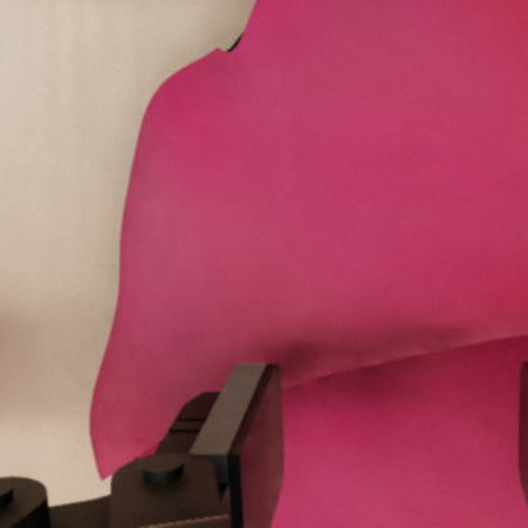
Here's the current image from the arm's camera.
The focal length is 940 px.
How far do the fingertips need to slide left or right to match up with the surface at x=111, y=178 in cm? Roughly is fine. 6 centimetres to the left.
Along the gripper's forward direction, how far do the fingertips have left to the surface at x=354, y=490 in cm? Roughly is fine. Around 3 centimetres.
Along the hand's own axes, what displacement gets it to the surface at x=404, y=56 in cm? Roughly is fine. 0 centimetres to the right, 6 centimetres up, 3 centimetres forward.
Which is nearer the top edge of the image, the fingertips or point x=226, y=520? The fingertips are closer to the top edge than point x=226, y=520.
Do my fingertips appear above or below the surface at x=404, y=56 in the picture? The fingertips appear below the surface at x=404, y=56 in the picture.
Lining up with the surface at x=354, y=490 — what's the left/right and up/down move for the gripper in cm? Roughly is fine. 1 centimetre to the left, 3 centimetres down.
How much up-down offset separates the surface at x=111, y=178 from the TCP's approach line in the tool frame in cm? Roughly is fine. 3 centimetres up.
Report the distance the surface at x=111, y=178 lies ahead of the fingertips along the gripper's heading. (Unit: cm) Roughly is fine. Around 6 centimetres.
